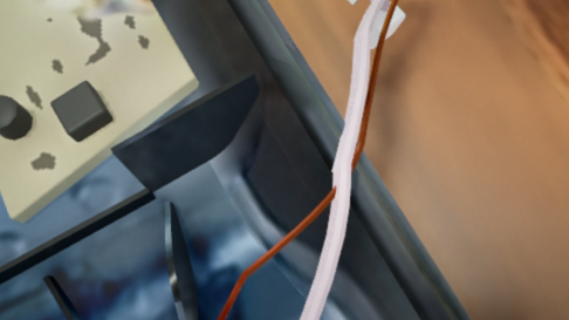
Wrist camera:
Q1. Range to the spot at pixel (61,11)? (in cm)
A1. Around 19.9 cm

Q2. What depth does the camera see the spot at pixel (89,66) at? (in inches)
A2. Around 7.6 in

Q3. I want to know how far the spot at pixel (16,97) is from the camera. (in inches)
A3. Around 7.5 in

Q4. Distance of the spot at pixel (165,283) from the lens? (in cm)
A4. Around 17.6 cm

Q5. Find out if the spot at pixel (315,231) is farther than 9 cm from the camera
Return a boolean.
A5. True

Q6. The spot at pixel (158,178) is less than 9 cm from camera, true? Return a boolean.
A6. False

